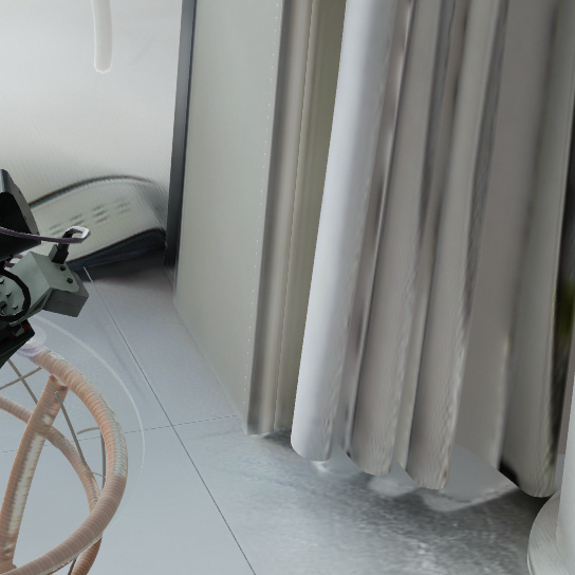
Query: Let me check the distance from the spot at (3, 234) to the spot at (17, 271). I need it in metres. No need to be exact. Number only.
Result: 0.1
Query: quick q: the spot at (3, 234) under 8.8 metres from the cam?
Result: Yep
Query: please estimate depth for the spot at (57, 310)
I need it in metres. No need to be exact. Number only.
Result: 3.8
Query: Please report the distance between the lens and the spot at (20, 303). I need it in metres. No need to be exact. Number only.
Result: 3.8
Query: What's the camera's distance to the spot at (17, 271) in metres? No need to be exact. Number only.
Result: 3.9
Query: Tell me the distance from the viewpoint to the spot at (25, 311). I need it in metres. No need to be exact. Number only.
Result: 3.8
